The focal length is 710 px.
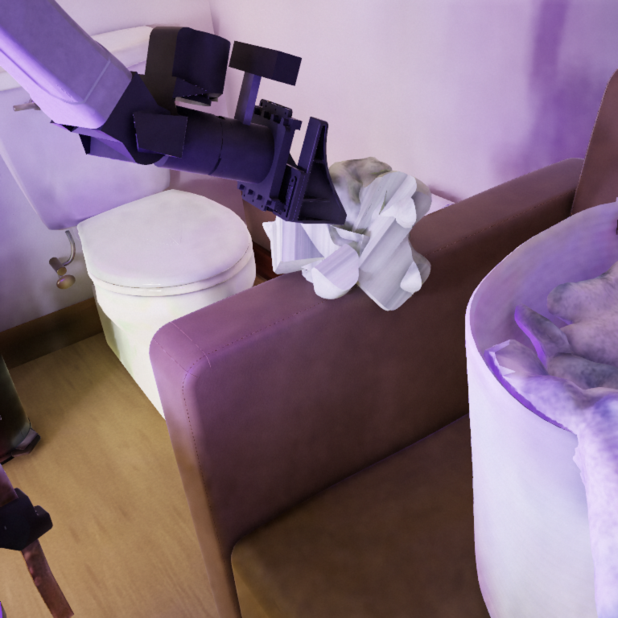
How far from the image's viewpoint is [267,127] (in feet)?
2.25

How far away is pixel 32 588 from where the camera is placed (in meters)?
1.35

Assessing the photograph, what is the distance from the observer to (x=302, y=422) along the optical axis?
806mm

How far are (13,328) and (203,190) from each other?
68.3 cm

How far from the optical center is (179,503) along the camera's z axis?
1498mm

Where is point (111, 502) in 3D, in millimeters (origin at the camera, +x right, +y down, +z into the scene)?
(-426, 418, 1524)

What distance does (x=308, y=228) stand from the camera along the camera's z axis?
773 millimetres

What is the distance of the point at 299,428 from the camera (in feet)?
2.65

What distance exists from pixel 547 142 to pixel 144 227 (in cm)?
90.3

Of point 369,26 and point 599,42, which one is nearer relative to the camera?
point 599,42

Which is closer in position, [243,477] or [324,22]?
[243,477]

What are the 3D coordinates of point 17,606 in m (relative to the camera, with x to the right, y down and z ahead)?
(-0.545, 0.555, 1.319)

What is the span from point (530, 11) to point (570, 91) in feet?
0.46

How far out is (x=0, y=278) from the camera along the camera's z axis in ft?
6.31

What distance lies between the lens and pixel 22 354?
6.684 ft

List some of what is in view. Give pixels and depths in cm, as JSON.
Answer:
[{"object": "cloth", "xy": [356, 254], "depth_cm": 74.1}]

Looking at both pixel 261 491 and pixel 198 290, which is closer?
pixel 261 491

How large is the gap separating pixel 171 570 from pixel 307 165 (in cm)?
96.6
